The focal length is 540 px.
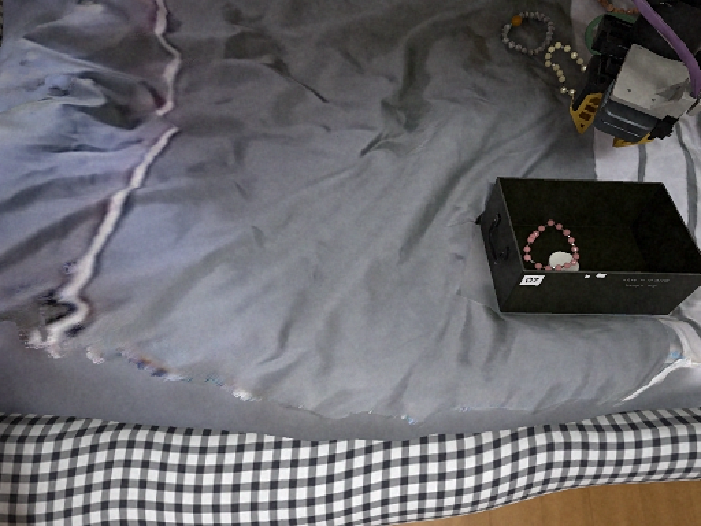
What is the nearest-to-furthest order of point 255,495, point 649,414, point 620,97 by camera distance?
1. point 620,97
2. point 255,495
3. point 649,414

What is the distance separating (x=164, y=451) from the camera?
0.499 m

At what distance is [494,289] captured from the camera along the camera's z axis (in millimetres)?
550

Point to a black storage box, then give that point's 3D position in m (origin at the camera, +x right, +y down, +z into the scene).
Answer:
(629, 278), at (0.255, 0.014, 0.491)

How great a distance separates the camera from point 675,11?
0.423 meters

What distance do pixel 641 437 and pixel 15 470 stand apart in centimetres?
58.6

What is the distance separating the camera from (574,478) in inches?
20.23

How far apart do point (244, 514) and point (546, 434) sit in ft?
0.953

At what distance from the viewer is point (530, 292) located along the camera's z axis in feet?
1.657

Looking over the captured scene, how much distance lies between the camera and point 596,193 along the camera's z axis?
1.872 ft

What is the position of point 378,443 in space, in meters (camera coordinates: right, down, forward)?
(0.026, 0.170, 0.506)

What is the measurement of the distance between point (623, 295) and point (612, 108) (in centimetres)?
18.5

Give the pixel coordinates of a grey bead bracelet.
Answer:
(505,40)

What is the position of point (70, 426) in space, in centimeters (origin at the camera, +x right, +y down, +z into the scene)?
(-27.0, 15.8, 51.7)

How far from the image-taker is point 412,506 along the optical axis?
495mm

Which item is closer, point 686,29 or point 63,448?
point 686,29

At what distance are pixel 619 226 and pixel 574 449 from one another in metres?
0.261

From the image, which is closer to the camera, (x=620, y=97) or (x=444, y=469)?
(x=620, y=97)

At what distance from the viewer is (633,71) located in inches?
16.77
